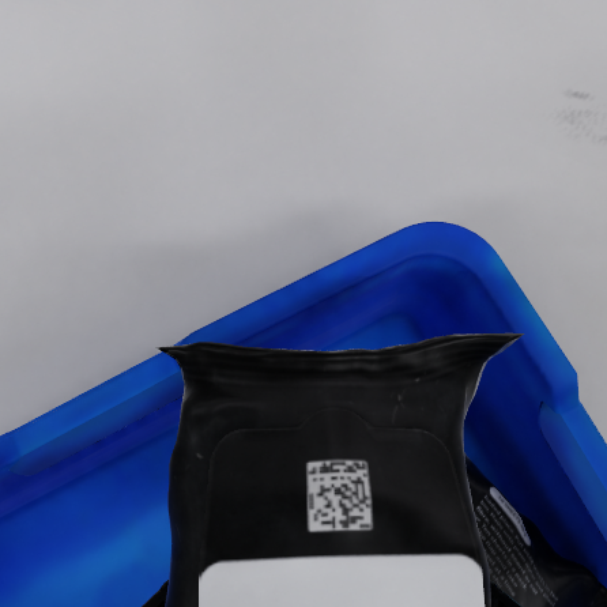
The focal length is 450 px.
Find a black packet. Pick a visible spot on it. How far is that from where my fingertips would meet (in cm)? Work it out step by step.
Where the fingertips would meet: at (327, 583), depth ~ 11.9 cm
Black packet: at (289, 519), depth ~ 8.9 cm
Forward = object depth - fingertip depth = 8.9 - 11.9 = -3.0 cm
Right of the fingertips ~ -0.9 cm
Down from the fingertips ~ -3.4 cm
Straight-line distance = sqrt(forward**2 + right**2 + down**2) = sqrt((-3.0)**2 + (-0.9)**2 + (-3.4)**2) = 4.6 cm
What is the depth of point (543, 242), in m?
0.243
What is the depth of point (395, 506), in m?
0.091
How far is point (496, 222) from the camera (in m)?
0.246
